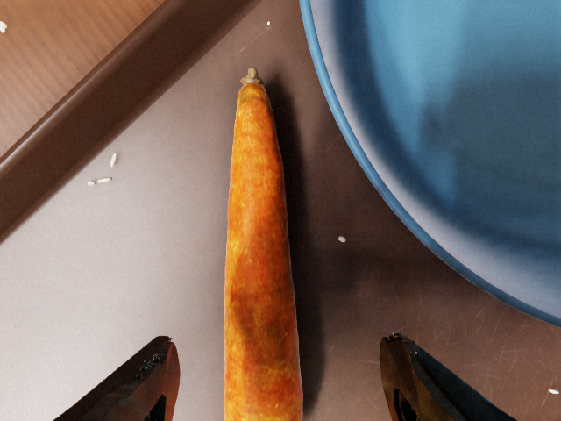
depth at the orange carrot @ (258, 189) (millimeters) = 116
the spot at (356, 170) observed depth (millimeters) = 139
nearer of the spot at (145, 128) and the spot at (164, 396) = spot at (164, 396)
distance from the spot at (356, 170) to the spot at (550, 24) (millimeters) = 87
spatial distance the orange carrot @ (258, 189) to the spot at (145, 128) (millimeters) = 52
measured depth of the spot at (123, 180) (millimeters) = 137
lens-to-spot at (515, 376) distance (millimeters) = 146
